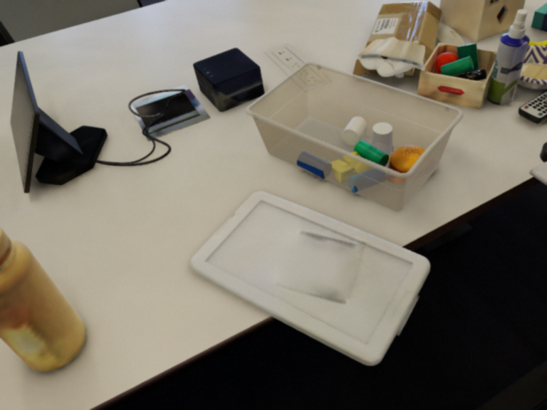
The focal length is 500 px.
> How far into the scene is the green cylinder @ (x=458, y=68), counting from the camera, in cm? Digits only.
103.9
> Of the tan water bottle @ (x=43, y=343) and the crumpled white material @ (x=397, y=62), is the latter farther from the camera? Answer yes or no.
yes
> How far back from the lens is point (x=529, y=396), in cm? Digits only.
126.5
> What distance is the white lid @ (x=275, y=235) from the camera at, in cm? Digits only.
83.1
> How far is the black tablet display @ (x=25, y=115) from where the picture was taken, in cm? Digits only.
94.2
> Could you work out the distance between the tan water bottle @ (x=43, y=343) and point (x=529, y=396), in cm? Digits only.
117.0
> How far into the scene is the translucent plastic storage bin @ (x=308, y=116), counting from the camera, in cm? Digits only.
105.6
> hey which is further back, point (x=206, y=112) or point (x=466, y=188)
point (x=206, y=112)
